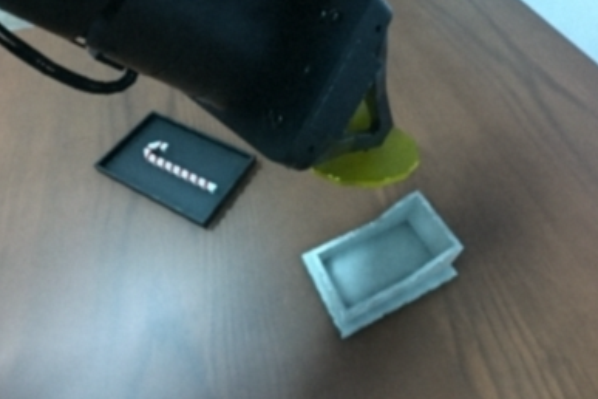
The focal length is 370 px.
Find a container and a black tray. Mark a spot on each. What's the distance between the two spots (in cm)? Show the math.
Container: at (368, 262), depth: about 31.8 cm
Black tray: at (142, 173), depth: about 38.6 cm
Offset across the image: about 23.6 cm
Depth offset = 38.6 - 31.8 = 6.8 cm
Total distance = sqrt(offset across the image^2 + depth offset^2) = sqrt(23.6^2 + 6.8^2) = 24.6 cm
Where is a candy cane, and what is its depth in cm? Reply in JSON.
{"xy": [147, 152], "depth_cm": 39.5}
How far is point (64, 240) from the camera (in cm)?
34.8
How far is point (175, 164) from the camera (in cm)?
39.2
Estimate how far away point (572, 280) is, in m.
0.313
